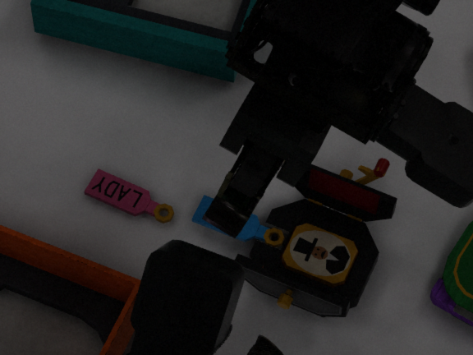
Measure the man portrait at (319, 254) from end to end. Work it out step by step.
Actual size: about 4.8 cm
Edge pixels: (289, 242), (351, 267)
Apparent size = sqrt((351 - 289)^2 + (267 - 242)^2) = 67 px
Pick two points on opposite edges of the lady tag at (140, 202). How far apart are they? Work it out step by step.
Actual size: about 6.8 cm
Edge pixels: (90, 180), (173, 217)
Apparent size = sqrt((173 - 90)^2 + (217 - 180)^2) = 91 px
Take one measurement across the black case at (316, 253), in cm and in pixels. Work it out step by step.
Actual size: about 12.7 cm
Edge pixels: (277, 305), (388, 160)
Apparent size = sqrt((388 - 277)^2 + (305 - 160)^2) = 183 px
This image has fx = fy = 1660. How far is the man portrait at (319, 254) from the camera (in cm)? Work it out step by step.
Depth = focal length * actual size / apparent size = 1660 * 4.8 / 67 = 118.9 cm
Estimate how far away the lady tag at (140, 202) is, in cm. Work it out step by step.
Depth = focal length * actual size / apparent size = 1660 * 6.8 / 91 = 124.0 cm
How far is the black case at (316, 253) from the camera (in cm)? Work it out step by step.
Depth = focal length * actual size / apparent size = 1660 * 12.7 / 183 = 115.2 cm
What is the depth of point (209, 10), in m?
1.302
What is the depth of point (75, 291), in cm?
116.4
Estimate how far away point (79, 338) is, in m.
1.155
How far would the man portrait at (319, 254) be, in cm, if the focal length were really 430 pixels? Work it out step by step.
Depth = focal length * actual size / apparent size = 430 * 4.8 / 67 = 30.8 cm
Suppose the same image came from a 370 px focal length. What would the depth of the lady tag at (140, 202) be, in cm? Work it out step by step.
Depth = focal length * actual size / apparent size = 370 * 6.8 / 91 = 27.6 cm
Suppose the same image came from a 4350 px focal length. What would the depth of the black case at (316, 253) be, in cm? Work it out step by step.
Depth = focal length * actual size / apparent size = 4350 * 12.7 / 183 = 301.9 cm
